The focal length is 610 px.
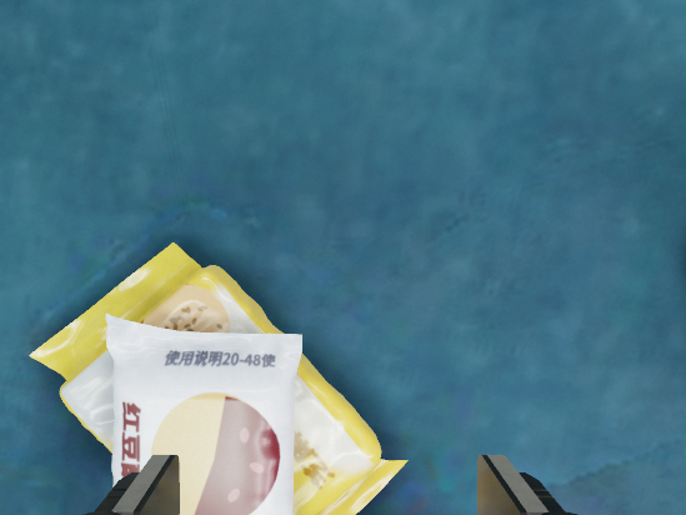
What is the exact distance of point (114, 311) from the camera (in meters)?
0.277

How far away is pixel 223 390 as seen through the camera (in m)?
0.240

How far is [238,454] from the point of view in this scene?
241 millimetres

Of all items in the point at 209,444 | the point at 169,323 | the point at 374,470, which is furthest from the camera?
the point at 374,470

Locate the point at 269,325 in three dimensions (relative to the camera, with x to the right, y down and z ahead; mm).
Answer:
(-33, 31, 274)

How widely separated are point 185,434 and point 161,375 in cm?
2.5

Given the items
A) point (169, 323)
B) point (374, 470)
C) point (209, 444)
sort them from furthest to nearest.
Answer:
point (374, 470)
point (169, 323)
point (209, 444)

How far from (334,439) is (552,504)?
0.435 feet

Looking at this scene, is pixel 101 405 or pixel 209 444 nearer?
pixel 209 444

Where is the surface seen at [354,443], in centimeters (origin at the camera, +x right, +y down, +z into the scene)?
(0.5, 8.2, 27.1)

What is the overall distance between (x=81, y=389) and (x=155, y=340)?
4.8 cm

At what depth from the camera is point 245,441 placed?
241 millimetres

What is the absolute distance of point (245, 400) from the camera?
0.787 feet

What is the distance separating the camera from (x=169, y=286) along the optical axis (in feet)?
0.911

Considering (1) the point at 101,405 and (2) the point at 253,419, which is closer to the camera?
(2) the point at 253,419

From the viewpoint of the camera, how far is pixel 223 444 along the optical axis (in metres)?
0.240

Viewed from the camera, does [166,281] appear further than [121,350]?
Yes

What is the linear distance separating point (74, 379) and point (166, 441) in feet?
0.201

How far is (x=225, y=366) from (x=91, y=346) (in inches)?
2.93

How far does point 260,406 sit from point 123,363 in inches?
2.40

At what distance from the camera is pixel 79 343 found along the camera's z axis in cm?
28.1

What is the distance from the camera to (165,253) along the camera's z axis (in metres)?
0.279

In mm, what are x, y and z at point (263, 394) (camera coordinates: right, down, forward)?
(-32, 54, 241)
